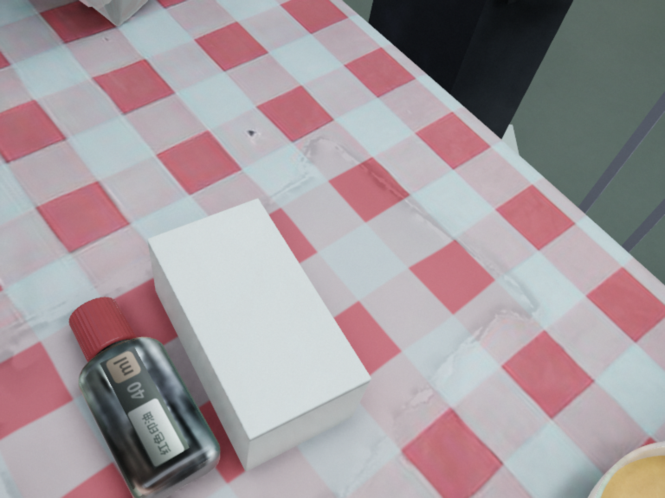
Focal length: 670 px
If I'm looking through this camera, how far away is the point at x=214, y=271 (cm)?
33.5

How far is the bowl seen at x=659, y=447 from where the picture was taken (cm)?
31.8

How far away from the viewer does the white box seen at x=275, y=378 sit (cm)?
30.9

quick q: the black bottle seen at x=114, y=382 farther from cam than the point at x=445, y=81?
No.

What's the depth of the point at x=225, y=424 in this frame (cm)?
33.8

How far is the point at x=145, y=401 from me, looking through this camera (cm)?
32.4

